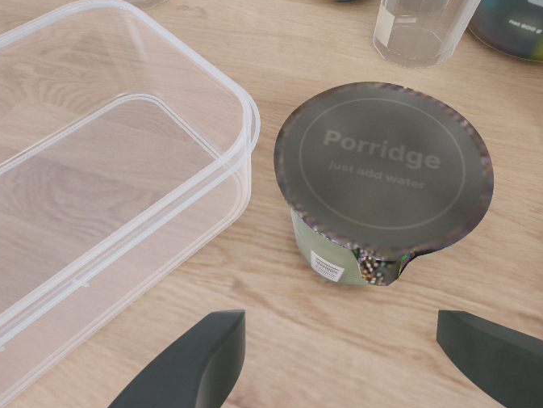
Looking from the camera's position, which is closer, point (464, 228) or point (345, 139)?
point (464, 228)

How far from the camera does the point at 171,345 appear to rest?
0.308 ft

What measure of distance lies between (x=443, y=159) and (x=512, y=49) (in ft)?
0.745

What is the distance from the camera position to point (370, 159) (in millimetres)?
140

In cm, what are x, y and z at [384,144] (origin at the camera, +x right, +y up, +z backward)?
(5.1, 2.6, -14.3)

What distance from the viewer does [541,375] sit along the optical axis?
90 millimetres

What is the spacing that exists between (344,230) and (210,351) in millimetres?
65

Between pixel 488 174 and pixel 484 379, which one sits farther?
pixel 488 174

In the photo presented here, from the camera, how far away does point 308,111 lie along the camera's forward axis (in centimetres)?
15.5

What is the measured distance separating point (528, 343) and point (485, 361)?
0.015 meters

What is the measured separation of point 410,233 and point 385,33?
22.2cm

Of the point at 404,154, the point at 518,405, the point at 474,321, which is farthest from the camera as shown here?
the point at 404,154

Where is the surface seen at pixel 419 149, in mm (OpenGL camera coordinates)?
(65, 24, -141)

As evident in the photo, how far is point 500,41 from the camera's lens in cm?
28.2

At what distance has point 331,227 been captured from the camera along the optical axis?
0.410 feet

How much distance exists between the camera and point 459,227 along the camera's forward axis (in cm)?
12.2

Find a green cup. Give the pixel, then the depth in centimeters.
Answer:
(411, 187), 13.2 centimeters

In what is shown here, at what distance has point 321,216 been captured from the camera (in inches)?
5.02
